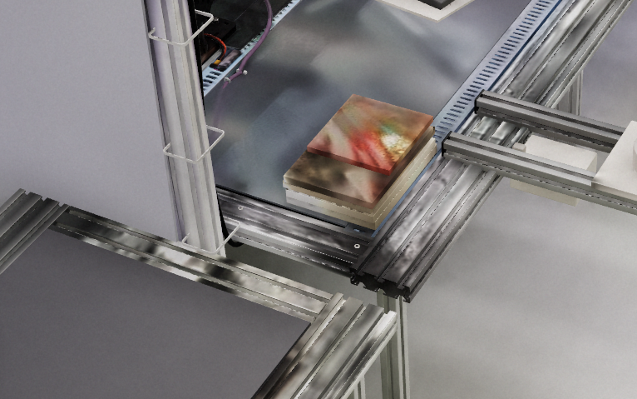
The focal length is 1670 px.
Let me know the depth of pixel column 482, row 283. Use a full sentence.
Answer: The distance from the camera to pixel column 482, row 283 is 3.30 meters.
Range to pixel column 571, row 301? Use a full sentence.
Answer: By my estimate, pixel column 571, row 301 is 3.25 meters from the camera.
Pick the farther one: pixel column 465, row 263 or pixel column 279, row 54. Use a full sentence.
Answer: Comparing pixel column 465, row 263 with pixel column 279, row 54, the object at greater depth is pixel column 465, row 263.
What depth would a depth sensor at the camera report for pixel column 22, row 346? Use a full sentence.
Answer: Seen from the camera, pixel column 22, row 346 lies at a depth of 2.14 meters.
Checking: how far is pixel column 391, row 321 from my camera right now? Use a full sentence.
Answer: Looking through the camera, pixel column 391, row 321 is about 2.14 meters away.
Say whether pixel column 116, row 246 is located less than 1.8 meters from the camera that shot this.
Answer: No.
